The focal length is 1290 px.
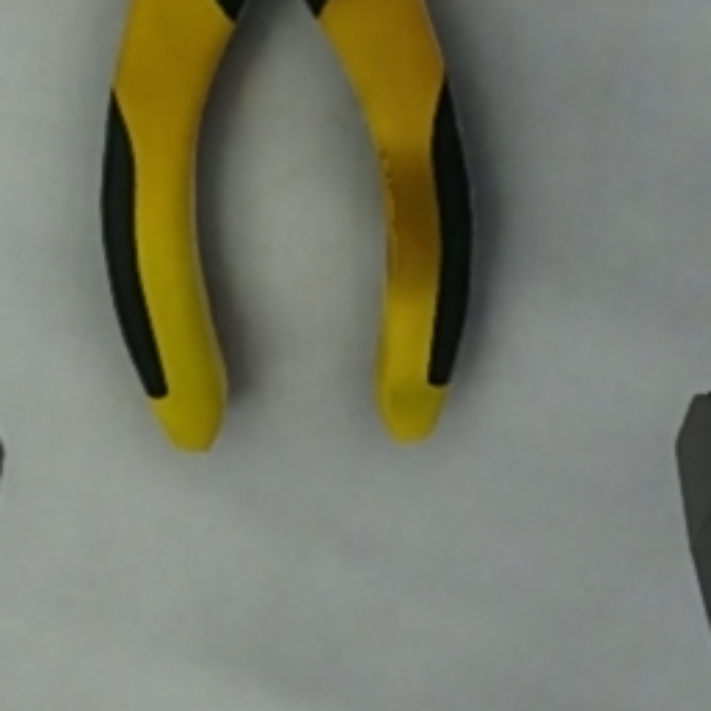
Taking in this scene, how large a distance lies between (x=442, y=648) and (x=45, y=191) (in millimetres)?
122

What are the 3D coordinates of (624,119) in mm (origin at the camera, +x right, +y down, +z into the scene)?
(43, -38, 204)

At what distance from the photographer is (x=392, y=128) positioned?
0.19m

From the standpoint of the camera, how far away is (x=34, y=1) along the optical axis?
0.628ft

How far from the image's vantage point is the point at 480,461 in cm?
24.0

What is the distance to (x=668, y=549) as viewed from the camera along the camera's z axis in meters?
0.25

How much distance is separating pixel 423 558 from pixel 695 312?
0.07 meters

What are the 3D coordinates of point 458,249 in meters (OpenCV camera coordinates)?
(0.016, -0.017, 0.200)

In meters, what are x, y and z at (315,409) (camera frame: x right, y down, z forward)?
(-0.007, 0.009, 0.232)

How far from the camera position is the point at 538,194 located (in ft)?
0.69

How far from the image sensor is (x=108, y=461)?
0.24m

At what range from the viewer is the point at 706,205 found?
8.37 inches

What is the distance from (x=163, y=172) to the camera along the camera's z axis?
0.629 ft

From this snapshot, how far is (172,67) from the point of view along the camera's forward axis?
0.18 meters
